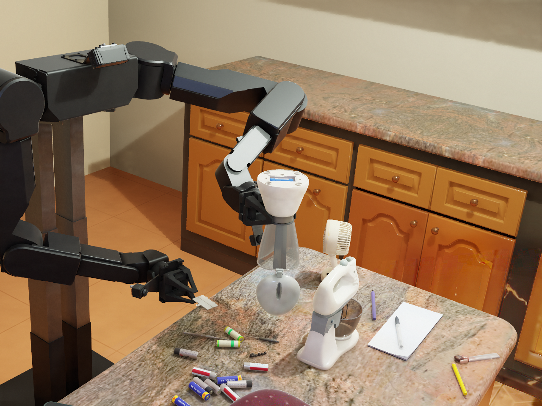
the white stand mixer at x=325, y=303-the white notepad at x=417, y=316 closer to camera = white stand mixer
lens-to-spot at pixel x=95, y=75 distance (m) = 1.65
viewer distance to the cream desk fan at x=336, y=234 (m) = 1.76
depth at the spot at pixel x=113, y=338 (m) = 3.03
